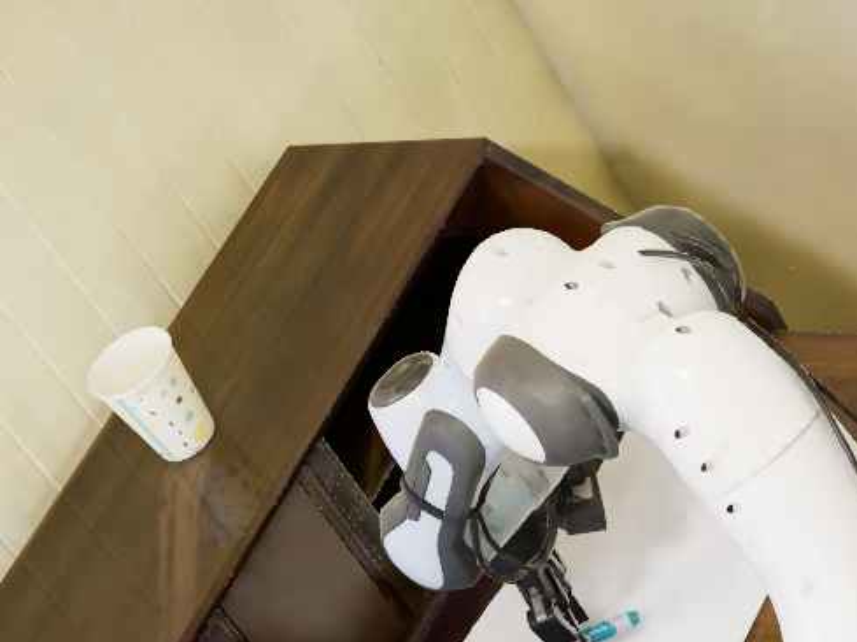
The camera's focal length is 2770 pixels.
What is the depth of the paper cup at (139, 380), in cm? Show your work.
True size ≈ 13.0 cm
Edge pixels: (117, 338), (180, 460)
Size in pixels = √((180 − 117)² + (460 − 338)²) = 137 px
Distance = focal length × true size / size in pixels = 2770 × 13.0 / 137 = 262.8 cm
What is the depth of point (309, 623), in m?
2.618
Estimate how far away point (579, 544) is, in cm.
270.6
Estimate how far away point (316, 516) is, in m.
2.617
